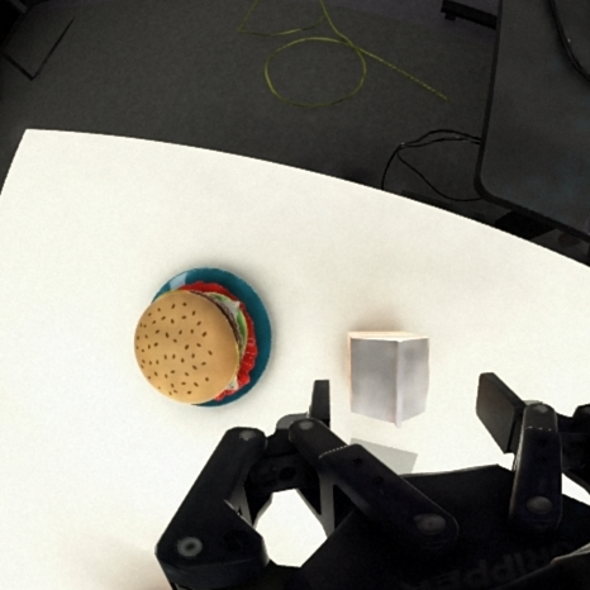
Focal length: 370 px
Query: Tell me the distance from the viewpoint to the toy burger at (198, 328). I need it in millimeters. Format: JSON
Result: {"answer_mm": 199}
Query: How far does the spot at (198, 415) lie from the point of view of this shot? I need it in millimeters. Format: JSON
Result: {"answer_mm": 262}
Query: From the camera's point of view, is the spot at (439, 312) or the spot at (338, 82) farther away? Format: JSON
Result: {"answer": "spot at (338, 82)"}
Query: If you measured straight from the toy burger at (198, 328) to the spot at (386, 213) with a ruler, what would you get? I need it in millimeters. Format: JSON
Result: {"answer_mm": 152}
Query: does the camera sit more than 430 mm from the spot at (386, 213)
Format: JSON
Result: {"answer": false}
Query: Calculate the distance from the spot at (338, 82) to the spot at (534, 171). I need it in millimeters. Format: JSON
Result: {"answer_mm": 987}
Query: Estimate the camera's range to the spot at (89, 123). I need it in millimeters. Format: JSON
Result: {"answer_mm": 1184}
